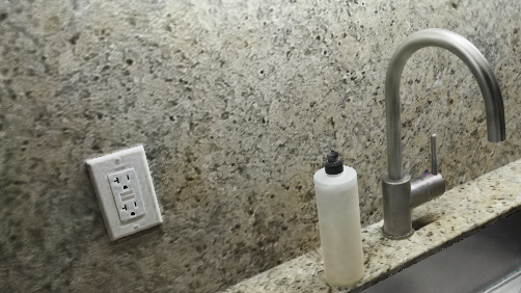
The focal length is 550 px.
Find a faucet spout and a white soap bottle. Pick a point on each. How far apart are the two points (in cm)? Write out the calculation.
Faucet spout: at (455, 44), depth ≈ 69.8 cm
White soap bottle: at (336, 211), depth ≈ 76.6 cm
Gap in the image plane ≈ 26.5 cm
Depth gap = 76.6 − 69.8 = 6.8 cm
Total distance = √(gap in the image plane² + depth gap²) = √(26.5² + 6.8²) = 27.4 cm
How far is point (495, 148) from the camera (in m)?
1.109
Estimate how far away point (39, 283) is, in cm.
67.8
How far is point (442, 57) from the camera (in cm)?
94.3
